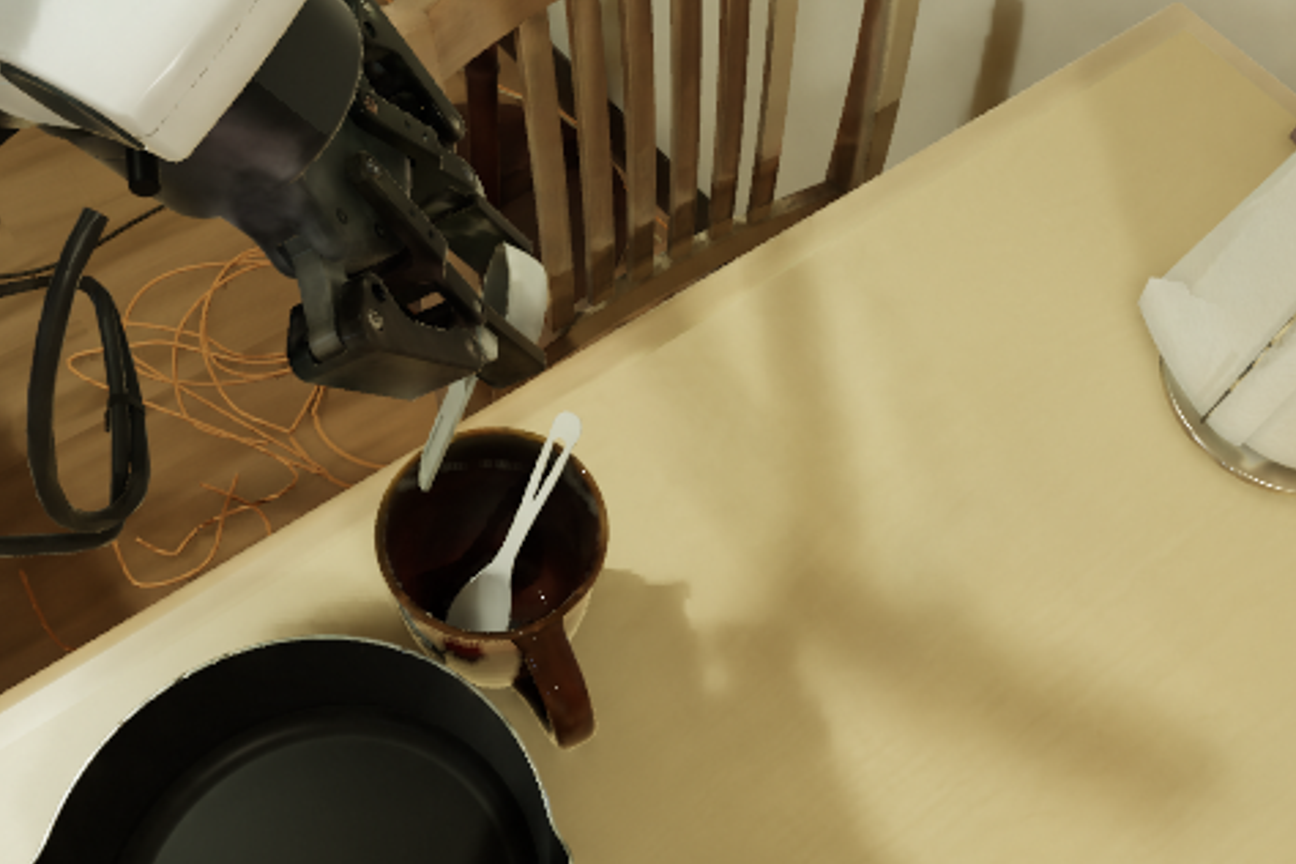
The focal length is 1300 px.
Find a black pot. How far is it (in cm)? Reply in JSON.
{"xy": [310, 783], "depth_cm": 62.3}
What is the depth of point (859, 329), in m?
0.808
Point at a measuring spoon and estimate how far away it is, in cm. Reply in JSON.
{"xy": [504, 288], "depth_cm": 47.0}
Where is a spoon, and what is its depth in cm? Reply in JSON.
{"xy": [488, 597], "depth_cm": 64.9}
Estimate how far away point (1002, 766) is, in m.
0.675
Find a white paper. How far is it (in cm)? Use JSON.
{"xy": [1280, 220], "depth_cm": 71.6}
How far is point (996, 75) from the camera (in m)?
1.214
